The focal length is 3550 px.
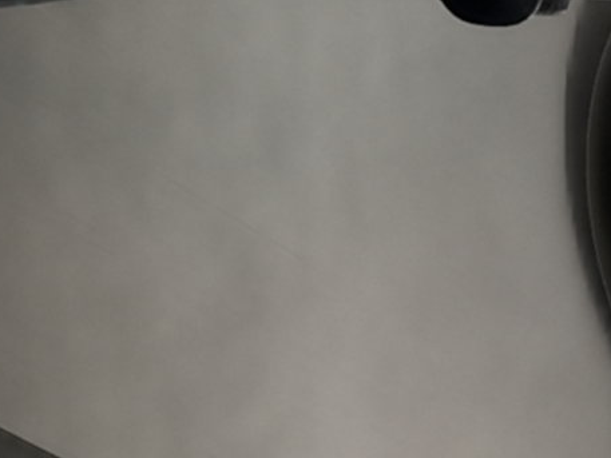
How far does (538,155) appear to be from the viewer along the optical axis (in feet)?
4.457

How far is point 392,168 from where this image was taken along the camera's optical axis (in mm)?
1293

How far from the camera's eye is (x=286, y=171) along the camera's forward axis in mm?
1250

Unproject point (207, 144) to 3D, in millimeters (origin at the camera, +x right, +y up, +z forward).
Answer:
(-34, 29, 1222)

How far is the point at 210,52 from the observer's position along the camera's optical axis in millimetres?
1231

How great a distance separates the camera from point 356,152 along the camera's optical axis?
1280mm

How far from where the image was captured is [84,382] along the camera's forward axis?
115.9 centimetres

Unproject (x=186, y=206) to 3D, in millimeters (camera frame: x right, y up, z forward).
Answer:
(-40, 8, 1209)

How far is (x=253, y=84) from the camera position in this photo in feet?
4.084

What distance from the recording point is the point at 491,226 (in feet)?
4.363

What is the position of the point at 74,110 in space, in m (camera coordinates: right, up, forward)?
(-0.076, 0.039, 1.177)

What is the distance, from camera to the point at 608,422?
1363 mm

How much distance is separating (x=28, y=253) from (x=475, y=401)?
224 mm
